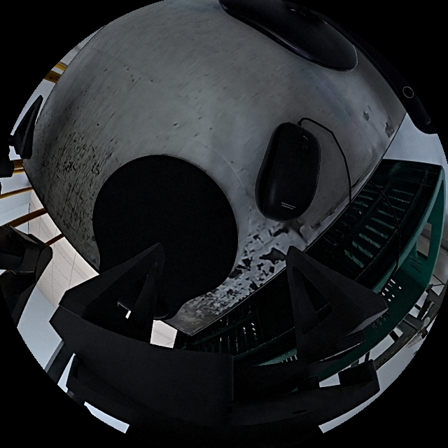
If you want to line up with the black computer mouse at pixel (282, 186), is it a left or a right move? right
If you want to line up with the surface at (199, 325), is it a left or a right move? left
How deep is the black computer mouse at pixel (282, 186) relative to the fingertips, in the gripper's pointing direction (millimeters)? 39mm
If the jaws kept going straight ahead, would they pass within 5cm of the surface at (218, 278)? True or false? false
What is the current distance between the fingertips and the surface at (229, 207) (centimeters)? 6.1cm
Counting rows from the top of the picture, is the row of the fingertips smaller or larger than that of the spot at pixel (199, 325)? smaller
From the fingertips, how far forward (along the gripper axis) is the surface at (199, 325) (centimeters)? 1.1cm
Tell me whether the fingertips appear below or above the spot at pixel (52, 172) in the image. below
